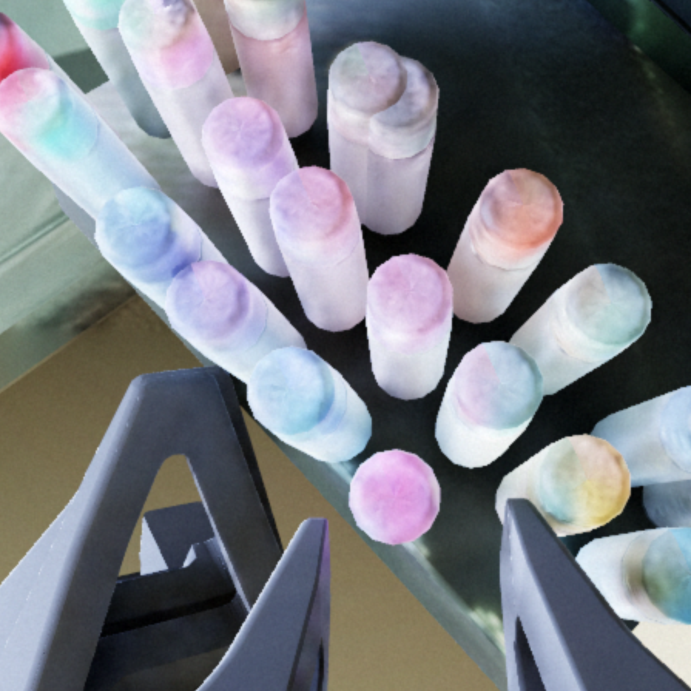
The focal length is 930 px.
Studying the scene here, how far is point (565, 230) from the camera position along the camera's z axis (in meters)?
0.189

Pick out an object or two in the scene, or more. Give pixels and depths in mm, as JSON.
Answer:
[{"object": "lilac paint marker", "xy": [227, 333], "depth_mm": 124}]

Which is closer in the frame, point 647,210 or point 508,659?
point 508,659

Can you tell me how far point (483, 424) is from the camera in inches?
4.63

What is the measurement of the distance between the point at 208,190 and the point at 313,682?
0.322 feet

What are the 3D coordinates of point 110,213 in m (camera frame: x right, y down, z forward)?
(-0.031, -0.017, 0.121)

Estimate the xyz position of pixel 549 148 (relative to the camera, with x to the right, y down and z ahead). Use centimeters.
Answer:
(4.4, -4.2, 19.6)

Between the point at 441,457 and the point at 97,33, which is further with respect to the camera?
the point at 441,457

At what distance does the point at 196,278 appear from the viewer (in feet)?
0.408

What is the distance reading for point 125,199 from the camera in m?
0.122

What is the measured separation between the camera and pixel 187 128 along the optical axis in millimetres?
154

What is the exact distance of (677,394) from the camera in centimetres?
12.4

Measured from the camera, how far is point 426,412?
0.560ft

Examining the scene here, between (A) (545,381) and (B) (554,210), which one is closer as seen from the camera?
(B) (554,210)

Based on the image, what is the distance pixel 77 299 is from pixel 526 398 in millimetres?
1374

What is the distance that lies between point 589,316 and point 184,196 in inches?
3.55

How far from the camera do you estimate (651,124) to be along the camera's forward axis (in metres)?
0.203

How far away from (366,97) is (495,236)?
2.7 cm
